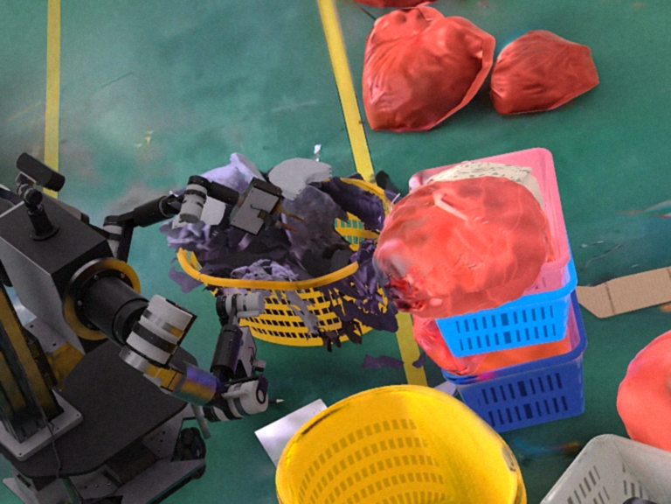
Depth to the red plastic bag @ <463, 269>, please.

about 4.3 m

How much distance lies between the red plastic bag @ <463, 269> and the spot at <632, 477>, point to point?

about 0.6 m

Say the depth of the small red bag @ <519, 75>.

about 5.8 m

